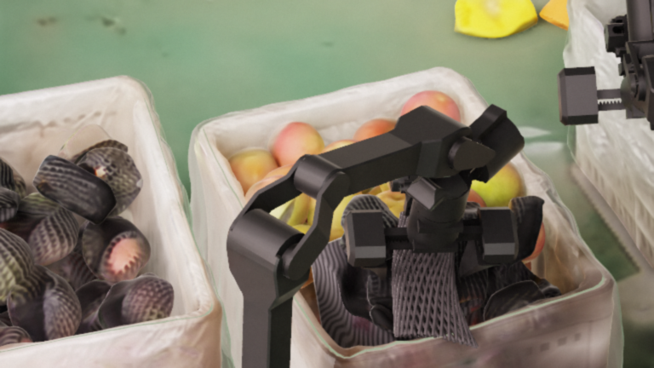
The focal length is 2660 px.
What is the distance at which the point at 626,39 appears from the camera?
2.850 m

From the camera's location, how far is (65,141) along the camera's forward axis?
3301 mm

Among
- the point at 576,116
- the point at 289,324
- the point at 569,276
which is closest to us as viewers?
the point at 289,324

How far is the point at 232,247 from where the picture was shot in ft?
8.622

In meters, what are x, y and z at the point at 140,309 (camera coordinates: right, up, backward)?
(-0.216, -0.145, -3.072)

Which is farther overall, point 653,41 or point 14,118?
point 14,118

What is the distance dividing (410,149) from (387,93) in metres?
0.611

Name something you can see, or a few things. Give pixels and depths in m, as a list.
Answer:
- dark grey foam net (447, 293): 2.960 m

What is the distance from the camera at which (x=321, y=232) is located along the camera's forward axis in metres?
2.617

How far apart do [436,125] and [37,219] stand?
2.090 feet

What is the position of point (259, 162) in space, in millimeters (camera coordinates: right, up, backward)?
(-83, 27, -3252)

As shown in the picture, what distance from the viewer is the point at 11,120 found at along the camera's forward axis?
332.7cm

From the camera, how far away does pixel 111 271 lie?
319.0 cm

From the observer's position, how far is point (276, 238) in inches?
102.41

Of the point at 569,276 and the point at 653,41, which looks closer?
the point at 653,41

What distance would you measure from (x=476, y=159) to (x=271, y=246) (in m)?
0.295

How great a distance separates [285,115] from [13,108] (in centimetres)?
34.1

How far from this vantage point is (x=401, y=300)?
295.8 centimetres
